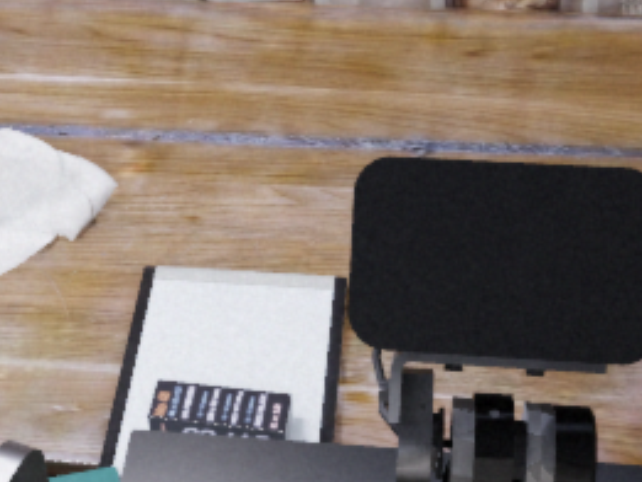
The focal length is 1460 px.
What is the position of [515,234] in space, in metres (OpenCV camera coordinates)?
(0.068, -0.002, 0.518)

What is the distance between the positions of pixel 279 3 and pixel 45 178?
0.43 m

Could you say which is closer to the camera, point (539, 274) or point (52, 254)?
point (539, 274)

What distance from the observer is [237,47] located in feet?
6.03

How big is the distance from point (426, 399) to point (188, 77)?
1.30 meters

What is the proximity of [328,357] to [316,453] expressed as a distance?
0.78m

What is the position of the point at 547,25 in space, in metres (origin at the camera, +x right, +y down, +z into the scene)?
(0.288, -0.274, 1.861)

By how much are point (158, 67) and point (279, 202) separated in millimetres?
288

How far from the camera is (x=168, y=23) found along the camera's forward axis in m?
1.87

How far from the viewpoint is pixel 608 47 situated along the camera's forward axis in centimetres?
182.9

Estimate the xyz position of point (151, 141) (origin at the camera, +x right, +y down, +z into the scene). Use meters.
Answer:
(-0.200, -0.117, 1.715)

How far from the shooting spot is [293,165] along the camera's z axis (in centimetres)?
168.4

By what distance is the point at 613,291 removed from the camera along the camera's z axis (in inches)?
20.32

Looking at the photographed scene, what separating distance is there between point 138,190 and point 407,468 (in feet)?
3.78

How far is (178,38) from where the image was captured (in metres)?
1.85

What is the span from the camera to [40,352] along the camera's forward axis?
1.49 m

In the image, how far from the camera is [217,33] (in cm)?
185.8

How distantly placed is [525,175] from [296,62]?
1.32 meters

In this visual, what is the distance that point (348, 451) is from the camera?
0.69m

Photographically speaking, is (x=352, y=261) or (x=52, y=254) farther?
(x=52, y=254)
